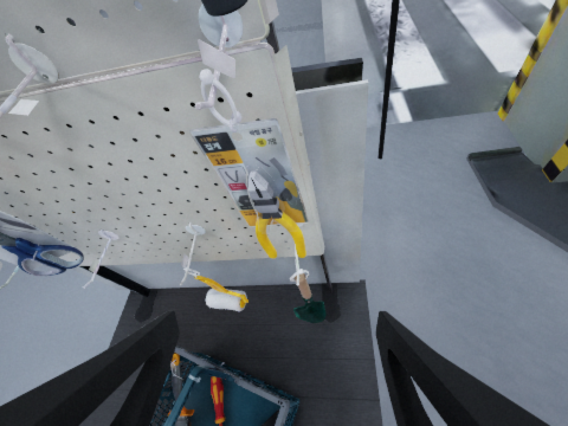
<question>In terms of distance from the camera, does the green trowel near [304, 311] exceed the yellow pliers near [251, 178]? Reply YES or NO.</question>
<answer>YES.</answer>
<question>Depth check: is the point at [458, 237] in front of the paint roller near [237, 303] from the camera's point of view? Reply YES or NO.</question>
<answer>NO.</answer>
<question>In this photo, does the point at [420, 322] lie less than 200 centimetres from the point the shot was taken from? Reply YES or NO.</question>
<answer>YES.</answer>
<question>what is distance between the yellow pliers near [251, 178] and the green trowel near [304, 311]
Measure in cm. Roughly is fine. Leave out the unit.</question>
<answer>39</answer>
